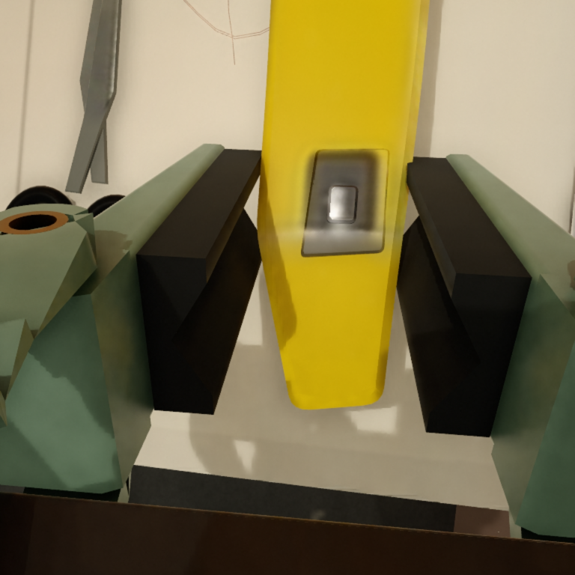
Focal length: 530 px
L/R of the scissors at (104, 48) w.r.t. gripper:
Left.
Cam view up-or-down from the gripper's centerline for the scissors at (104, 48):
Up.
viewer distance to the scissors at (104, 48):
0.143 metres.
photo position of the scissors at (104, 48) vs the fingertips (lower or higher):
Higher.
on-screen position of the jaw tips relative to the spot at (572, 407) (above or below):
Above.
